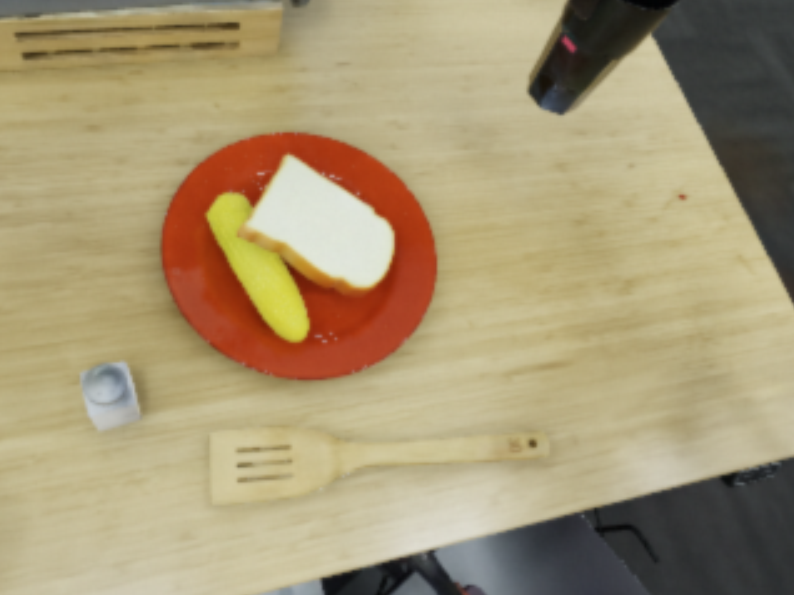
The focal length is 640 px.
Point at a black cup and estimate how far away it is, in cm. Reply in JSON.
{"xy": [573, 48], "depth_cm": 53.3}
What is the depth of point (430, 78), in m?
0.741
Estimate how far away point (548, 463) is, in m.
0.579
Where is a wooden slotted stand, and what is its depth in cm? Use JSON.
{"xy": [263, 36], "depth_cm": 68.0}
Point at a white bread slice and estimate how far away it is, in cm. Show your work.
Location: (295, 221)
Opposite edges: (262, 194), (386, 272)
Apparent size = sqrt((386 - 262)^2 + (272 - 194)^2) = 146 px
True size: about 13.3 cm
Depth = focal length * true size / apparent size = 640 * 13.3 / 146 = 58.3 cm
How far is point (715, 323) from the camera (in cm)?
67.7
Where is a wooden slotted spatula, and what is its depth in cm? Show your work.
Location: (310, 448)
Opposite edges: (209, 469), (546, 437)
Apparent size = sqrt((546 - 209)^2 + (469 - 437)^2) = 339 px
True size: about 29.8 cm
Depth = focal length * true size / apparent size = 640 * 29.8 / 339 = 56.3 cm
